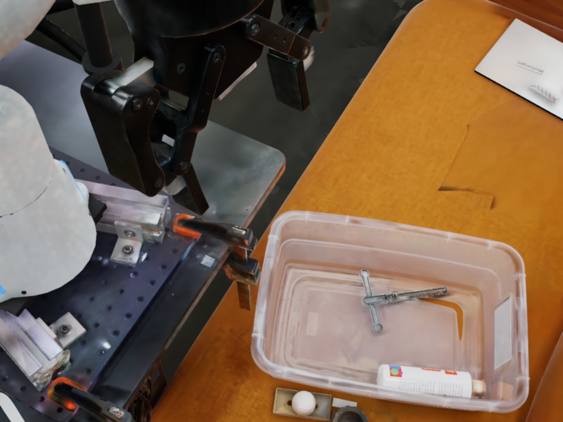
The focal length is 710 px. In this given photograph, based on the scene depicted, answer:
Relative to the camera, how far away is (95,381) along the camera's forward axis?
81.4 centimetres

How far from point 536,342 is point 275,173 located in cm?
56.2

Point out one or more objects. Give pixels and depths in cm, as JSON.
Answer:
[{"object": "white rectangular slab", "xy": [529, 42], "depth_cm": 156.4}]

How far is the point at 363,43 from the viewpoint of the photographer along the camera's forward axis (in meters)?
2.197

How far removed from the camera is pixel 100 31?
103.4 cm

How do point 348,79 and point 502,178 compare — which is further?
point 348,79

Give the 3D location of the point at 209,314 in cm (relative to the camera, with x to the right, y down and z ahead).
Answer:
(-16.9, 24.3, 168.2)

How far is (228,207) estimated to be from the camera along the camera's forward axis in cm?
96.0

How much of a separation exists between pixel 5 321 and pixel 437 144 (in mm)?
902

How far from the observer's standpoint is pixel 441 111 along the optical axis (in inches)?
57.41

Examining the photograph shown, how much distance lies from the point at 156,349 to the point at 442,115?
2.790ft

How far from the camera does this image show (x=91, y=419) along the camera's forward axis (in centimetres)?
79.7

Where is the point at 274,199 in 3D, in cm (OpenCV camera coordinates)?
(-1.9, -2.9, 186.6)

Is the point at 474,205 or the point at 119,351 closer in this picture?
the point at 119,351

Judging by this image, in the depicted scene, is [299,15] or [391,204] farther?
[391,204]

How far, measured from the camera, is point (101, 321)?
850 millimetres

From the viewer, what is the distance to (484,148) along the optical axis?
1413mm

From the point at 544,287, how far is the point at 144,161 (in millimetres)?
1089
